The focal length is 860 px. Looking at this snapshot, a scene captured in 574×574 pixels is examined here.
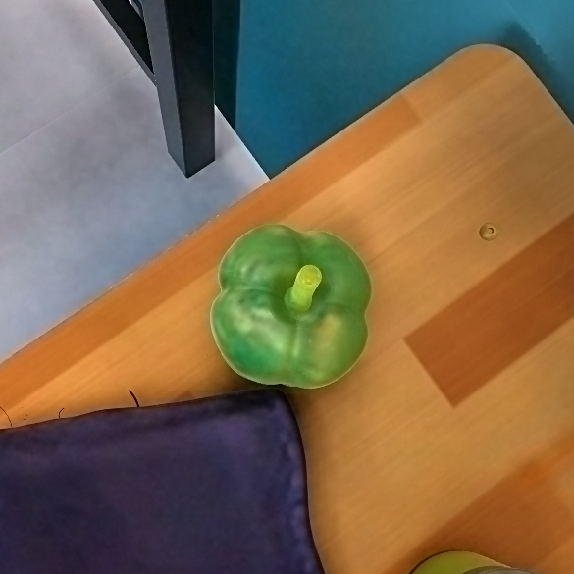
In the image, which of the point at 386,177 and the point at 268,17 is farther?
the point at 268,17

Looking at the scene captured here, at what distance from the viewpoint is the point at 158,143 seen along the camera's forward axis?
859 mm

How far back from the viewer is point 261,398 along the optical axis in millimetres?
285

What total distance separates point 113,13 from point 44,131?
6.73 inches

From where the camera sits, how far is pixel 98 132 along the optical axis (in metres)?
0.857

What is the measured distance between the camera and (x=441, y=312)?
0.304 metres

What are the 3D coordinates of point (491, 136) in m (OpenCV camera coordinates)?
(0.074, -0.055, 0.318)

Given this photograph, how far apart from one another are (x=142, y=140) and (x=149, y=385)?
1.976ft

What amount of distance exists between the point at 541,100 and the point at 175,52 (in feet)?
1.072

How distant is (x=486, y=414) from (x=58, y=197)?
0.630m

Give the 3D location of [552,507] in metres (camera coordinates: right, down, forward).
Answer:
(0.091, 0.076, 0.294)

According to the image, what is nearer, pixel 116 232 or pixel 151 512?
pixel 151 512

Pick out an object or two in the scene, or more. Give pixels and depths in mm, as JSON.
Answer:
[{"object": "green bell pepper", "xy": [273, 272], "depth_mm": 243}]

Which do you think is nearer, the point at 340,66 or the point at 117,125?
the point at 340,66

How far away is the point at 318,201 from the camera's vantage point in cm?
30.8

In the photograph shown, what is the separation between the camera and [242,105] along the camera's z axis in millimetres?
744

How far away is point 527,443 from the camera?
0.298 meters

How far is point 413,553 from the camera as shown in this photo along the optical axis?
28.8 centimetres
